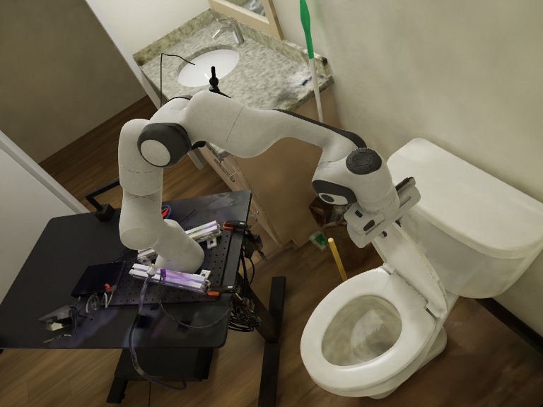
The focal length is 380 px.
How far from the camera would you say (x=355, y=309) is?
1.480 metres

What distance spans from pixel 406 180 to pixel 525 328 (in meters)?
1.018

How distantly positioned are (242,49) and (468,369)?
177.9cm

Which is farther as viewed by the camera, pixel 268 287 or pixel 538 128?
pixel 268 287

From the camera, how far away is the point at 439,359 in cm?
155.4

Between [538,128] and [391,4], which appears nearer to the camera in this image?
[538,128]

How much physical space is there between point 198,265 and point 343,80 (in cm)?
89.6

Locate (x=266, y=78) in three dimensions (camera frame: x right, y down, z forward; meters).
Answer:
(-0.024, -0.558, 1.693)

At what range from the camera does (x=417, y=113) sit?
121.5 cm

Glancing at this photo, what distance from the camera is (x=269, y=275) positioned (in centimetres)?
207.0

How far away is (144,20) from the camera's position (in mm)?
2133

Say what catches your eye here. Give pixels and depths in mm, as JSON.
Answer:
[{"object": "plunger", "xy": [330, 241], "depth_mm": 1468}, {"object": "long thin pole", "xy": [306, 21], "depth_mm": 1311}, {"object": "white toilet seat", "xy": [376, 373], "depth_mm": 1189}, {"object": "white toilet lid", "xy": [416, 264], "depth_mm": 1092}]

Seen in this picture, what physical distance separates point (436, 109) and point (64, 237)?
154.2 centimetres

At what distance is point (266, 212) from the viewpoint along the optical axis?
1827 mm

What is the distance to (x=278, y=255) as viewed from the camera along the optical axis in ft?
7.003

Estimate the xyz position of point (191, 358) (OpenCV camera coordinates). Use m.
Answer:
(-0.361, 0.705, 1.718)

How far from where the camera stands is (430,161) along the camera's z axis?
115.8 cm
